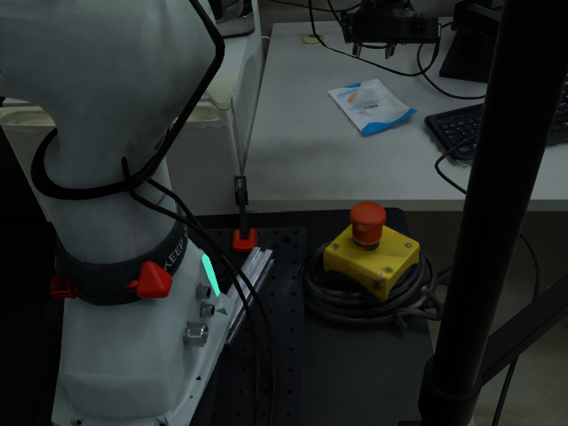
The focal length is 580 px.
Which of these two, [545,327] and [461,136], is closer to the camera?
[545,327]

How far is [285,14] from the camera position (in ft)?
5.539

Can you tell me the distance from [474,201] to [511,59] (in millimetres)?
86

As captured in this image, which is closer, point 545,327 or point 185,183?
point 545,327

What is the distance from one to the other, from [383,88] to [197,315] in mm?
934

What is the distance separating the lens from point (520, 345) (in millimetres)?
484

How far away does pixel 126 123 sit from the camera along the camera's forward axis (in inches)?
15.62

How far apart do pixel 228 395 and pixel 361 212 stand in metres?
0.239

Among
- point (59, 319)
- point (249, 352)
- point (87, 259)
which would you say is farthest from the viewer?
point (59, 319)

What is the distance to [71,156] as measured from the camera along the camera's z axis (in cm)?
42.4

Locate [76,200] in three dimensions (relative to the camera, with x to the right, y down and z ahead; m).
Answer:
(-0.162, -0.010, 0.457)

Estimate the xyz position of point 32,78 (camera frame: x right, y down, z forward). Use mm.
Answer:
(-165, -88, 383)

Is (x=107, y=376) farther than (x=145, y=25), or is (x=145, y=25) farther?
(x=107, y=376)

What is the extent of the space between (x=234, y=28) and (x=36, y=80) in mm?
996

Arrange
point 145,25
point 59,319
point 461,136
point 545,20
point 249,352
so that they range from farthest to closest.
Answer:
point 461,136 → point 59,319 → point 249,352 → point 145,25 → point 545,20

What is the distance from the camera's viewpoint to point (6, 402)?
0.628m

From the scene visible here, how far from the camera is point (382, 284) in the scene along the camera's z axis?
0.629 meters

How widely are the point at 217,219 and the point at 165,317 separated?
0.287 metres

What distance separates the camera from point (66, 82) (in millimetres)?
374

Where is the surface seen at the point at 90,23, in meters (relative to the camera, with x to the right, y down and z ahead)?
(-0.117, -0.114, 0.352)

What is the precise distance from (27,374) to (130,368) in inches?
7.33

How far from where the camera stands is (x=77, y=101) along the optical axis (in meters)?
0.382

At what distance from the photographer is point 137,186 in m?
0.463
